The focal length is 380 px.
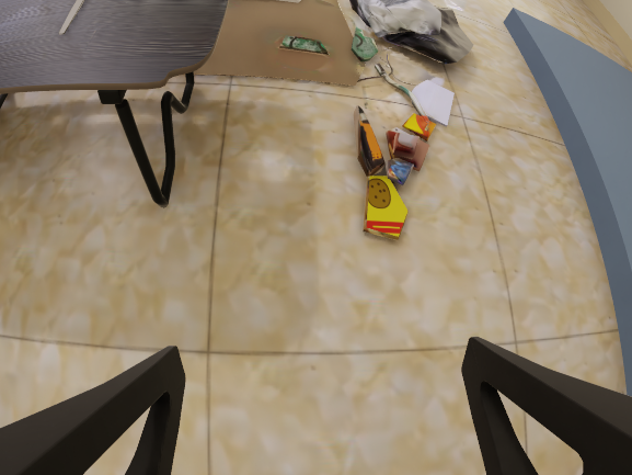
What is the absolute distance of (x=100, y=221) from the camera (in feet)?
1.681

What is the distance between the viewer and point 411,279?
57.6 centimetres

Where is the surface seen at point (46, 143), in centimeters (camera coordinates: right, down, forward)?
(-47.1, -17.3, 54.7)

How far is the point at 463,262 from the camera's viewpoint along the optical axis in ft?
2.000

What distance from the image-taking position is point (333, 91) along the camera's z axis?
0.715m

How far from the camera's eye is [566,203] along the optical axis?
742 millimetres

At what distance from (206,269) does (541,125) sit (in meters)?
0.867

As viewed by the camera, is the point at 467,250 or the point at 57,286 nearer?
the point at 57,286

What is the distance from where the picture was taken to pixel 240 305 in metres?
0.506

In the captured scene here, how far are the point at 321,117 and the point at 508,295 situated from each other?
1.502 feet

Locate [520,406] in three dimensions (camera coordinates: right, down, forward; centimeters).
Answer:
(4.9, 4.0, 7.6)

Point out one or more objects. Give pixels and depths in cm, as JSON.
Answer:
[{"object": "yellow printed pack", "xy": [382, 195], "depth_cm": 61.5}, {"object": "cardboard sheet", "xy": [261, 26], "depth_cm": 76.1}, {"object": "green circuit board", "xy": [294, 44], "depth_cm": 74.3}]

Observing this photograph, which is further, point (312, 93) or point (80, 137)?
point (312, 93)

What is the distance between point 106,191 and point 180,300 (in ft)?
0.709

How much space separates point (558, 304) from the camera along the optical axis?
2.035ft

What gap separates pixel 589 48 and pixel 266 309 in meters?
1.477

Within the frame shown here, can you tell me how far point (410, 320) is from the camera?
546 mm

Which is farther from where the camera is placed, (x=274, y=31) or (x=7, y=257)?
(x=274, y=31)
